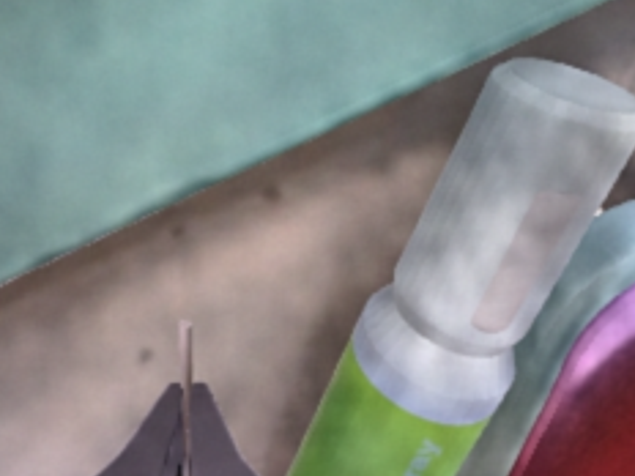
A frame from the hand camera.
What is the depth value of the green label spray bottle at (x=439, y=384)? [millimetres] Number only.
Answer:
120
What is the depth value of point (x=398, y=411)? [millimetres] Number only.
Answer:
123
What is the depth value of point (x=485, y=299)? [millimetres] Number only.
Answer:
114
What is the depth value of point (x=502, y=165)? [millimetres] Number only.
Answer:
107
